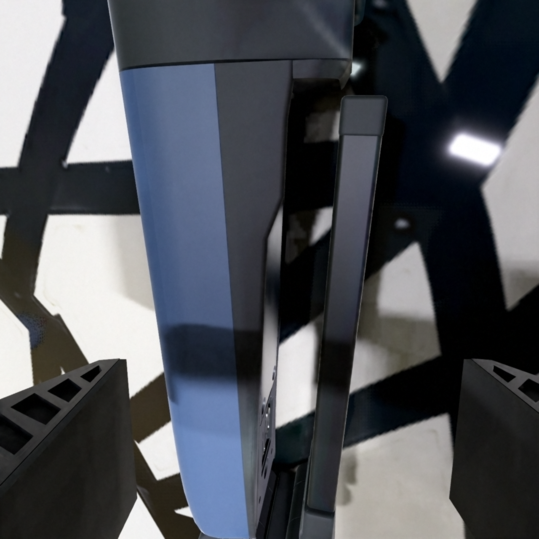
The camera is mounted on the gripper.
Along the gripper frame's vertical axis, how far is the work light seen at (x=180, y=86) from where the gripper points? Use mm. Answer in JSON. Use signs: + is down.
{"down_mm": -59}

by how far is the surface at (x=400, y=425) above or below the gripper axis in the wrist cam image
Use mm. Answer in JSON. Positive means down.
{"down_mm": 30}

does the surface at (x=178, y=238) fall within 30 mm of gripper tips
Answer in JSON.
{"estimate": false}

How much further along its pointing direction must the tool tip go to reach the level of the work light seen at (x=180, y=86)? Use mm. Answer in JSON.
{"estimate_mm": 7}

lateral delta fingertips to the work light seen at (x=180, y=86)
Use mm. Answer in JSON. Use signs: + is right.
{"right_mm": -20}

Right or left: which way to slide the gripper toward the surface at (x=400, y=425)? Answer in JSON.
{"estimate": "right"}

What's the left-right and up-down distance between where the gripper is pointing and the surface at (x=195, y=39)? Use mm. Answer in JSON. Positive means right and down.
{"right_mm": -17, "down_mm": -66}

